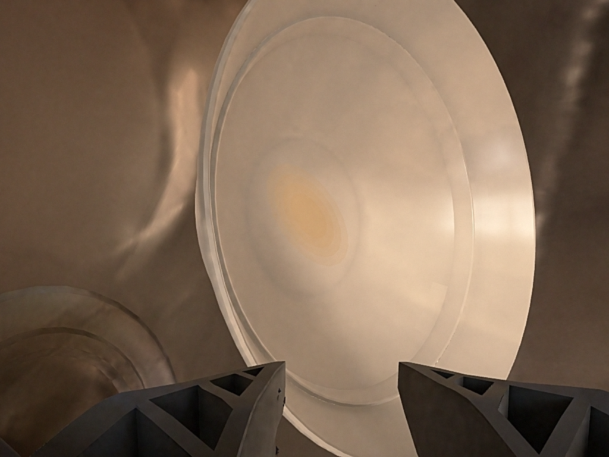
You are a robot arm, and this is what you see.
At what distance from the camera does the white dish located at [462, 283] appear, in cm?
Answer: approx. 30.0 cm
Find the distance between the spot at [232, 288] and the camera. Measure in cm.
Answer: approx. 20.7 cm
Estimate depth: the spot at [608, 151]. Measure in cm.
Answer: approx. 44.8 cm
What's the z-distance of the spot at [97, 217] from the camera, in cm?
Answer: approx. 24.9 cm
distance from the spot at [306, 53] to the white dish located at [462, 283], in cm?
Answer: approx. 12.3 cm
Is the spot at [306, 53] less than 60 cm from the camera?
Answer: yes
